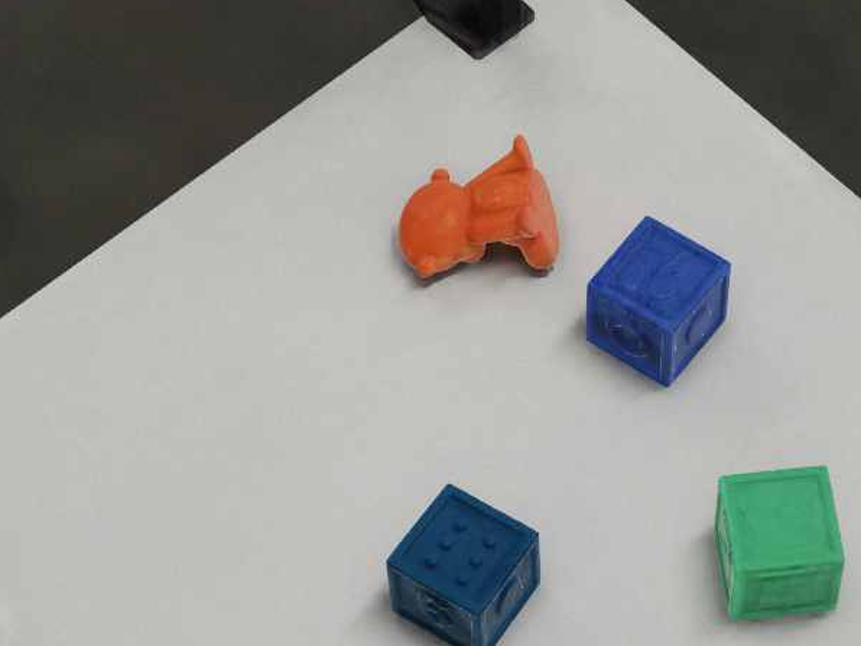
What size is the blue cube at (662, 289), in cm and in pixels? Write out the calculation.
Physical span ~ 7.5 cm
Edges: (620, 361), (693, 239)
Apparent span = sqrt((693 - 620)**2 + (361 - 239)**2) = 142 px
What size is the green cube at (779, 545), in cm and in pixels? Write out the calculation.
Physical span ~ 7.4 cm
Edges: (771, 471), (787, 615)
Apparent span = sqrt((787 - 771)**2 + (615 - 471)**2) = 145 px
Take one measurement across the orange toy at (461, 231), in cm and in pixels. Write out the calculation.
Physical span ~ 8.7 cm
Edges: (403, 256), (550, 193)
Apparent span = sqrt((550 - 403)**2 + (256 - 193)**2) = 160 px
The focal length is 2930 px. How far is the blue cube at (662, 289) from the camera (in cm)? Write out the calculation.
Distance from the camera = focal length * physical span / apparent span = 2930 * 7.5 / 142 = 154.8 cm
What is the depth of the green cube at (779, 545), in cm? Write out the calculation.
Distance from the camera = focal length * physical span / apparent span = 2930 * 7.4 / 145 = 149.5 cm
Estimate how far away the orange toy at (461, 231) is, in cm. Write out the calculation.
Distance from the camera = focal length * physical span / apparent span = 2930 * 8.7 / 160 = 159.3 cm
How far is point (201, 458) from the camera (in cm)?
152.0
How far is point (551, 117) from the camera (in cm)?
162.6
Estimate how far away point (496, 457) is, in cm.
151.6
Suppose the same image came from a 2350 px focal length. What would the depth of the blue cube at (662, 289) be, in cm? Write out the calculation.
Distance from the camera = focal length * physical span / apparent span = 2350 * 7.5 / 142 = 124.1 cm
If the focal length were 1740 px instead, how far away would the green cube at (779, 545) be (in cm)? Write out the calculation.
Distance from the camera = focal length * physical span / apparent span = 1740 * 7.4 / 145 = 88.8 cm
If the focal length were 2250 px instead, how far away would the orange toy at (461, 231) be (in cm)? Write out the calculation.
Distance from the camera = focal length * physical span / apparent span = 2250 * 8.7 / 160 = 122.3 cm
